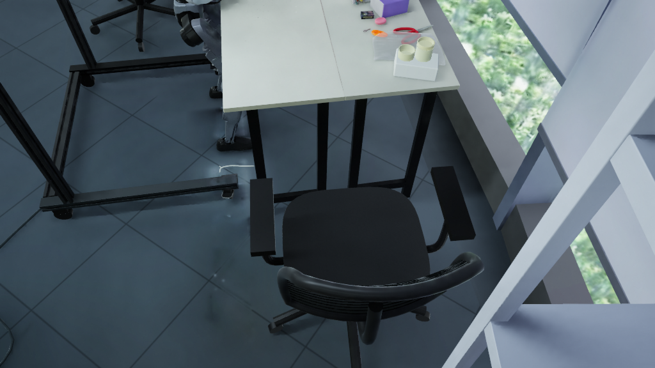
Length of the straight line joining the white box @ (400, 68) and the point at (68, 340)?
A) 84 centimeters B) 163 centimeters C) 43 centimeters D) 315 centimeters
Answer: B) 163 centimeters
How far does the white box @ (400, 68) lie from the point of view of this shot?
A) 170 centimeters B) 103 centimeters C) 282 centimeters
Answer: A) 170 centimeters
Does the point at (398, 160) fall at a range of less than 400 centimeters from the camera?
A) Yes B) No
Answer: A) Yes
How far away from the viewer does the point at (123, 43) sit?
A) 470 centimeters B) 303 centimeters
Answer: B) 303 centimeters
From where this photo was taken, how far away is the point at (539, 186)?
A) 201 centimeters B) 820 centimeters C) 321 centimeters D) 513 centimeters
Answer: A) 201 centimeters
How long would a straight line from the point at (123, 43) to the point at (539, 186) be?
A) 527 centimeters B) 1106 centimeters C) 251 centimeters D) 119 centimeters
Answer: C) 251 centimeters
